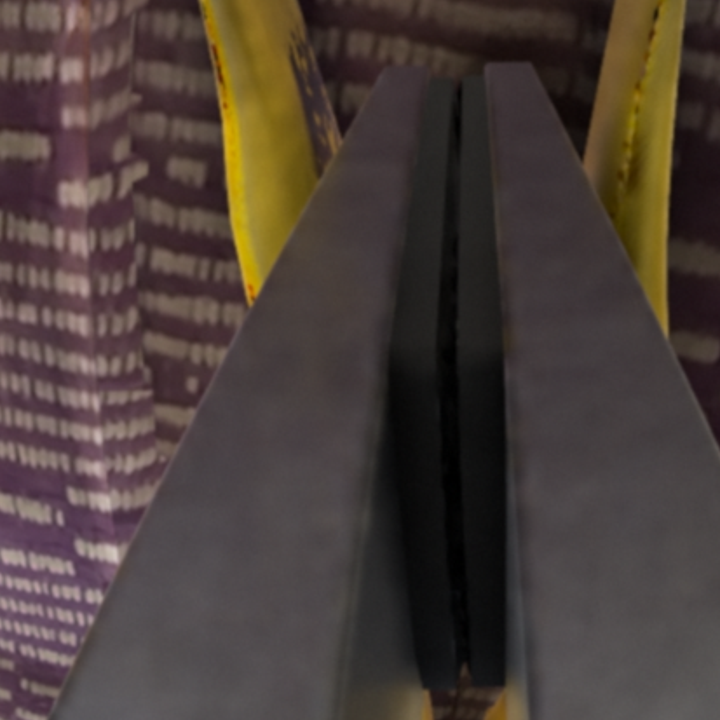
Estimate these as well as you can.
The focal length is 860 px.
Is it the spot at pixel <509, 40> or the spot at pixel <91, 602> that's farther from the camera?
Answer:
spot at pixel <91, 602>
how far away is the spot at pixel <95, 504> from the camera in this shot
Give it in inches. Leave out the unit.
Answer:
5.0
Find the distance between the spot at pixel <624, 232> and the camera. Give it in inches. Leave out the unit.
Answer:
2.7
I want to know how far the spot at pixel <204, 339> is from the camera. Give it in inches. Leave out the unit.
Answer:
4.4
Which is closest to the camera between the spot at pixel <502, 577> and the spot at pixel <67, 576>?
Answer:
spot at pixel <502, 577>
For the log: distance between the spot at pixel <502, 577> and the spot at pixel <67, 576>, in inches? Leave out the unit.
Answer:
4.5
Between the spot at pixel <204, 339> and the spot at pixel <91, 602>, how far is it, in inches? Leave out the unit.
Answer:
2.3
